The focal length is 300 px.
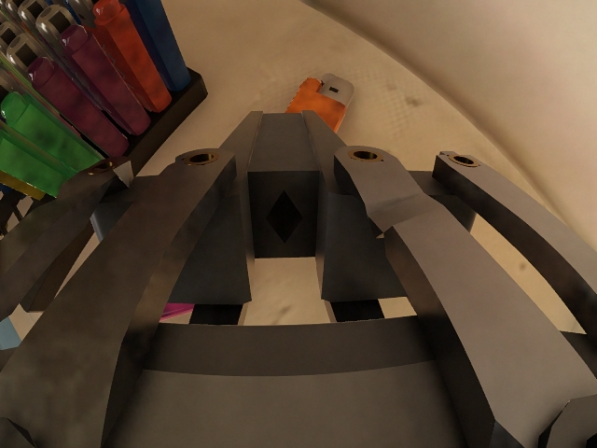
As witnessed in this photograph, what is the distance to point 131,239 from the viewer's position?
2.7 cm

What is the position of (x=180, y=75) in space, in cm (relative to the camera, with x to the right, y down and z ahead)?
(-5.0, -6.3, 11.0)

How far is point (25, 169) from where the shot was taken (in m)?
0.067

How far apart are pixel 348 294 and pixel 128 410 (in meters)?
0.046

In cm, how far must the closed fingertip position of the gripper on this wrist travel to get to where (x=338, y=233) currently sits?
6.7

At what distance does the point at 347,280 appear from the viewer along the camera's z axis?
0.055 meters

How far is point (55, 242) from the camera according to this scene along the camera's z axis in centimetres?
3.0

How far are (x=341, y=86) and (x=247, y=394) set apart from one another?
0.132 meters

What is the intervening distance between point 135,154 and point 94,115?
31 millimetres

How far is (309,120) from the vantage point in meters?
0.089

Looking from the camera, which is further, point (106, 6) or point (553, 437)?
point (106, 6)

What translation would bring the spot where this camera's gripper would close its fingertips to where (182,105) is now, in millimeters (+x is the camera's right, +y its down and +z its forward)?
(-46, -23, 14)

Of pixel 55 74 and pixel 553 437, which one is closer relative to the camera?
pixel 553 437

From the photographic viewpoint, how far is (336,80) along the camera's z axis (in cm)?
12.6

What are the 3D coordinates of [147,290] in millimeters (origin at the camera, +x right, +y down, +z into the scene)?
(-12, 5, 22)

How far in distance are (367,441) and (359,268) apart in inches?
1.53

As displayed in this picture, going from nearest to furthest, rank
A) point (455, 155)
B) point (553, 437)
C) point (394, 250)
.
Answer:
point (553, 437)
point (394, 250)
point (455, 155)

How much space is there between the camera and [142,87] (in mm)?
97

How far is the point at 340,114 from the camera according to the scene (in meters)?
0.123

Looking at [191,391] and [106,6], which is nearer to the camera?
[191,391]

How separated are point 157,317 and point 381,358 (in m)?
0.019

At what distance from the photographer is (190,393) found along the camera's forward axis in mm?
19

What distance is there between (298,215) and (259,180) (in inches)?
0.51

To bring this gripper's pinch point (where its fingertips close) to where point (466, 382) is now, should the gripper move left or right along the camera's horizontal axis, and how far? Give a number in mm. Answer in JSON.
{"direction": "right", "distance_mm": 17}

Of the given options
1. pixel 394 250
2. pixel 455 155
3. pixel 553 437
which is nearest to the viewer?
pixel 553 437

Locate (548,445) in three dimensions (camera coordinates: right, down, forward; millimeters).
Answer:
(14, 12, 9)

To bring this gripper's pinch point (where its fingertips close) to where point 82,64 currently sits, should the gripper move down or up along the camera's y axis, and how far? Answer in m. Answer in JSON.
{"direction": "up", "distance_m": 0.019}
